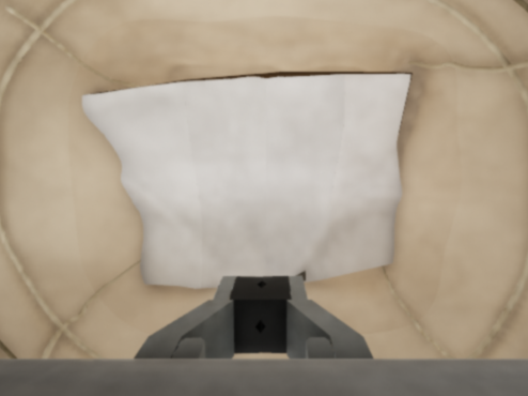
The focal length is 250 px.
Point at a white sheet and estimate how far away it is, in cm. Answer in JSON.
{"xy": [275, 206], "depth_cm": 24.4}
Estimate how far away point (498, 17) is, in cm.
10.5
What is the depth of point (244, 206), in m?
0.24
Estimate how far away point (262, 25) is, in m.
0.17
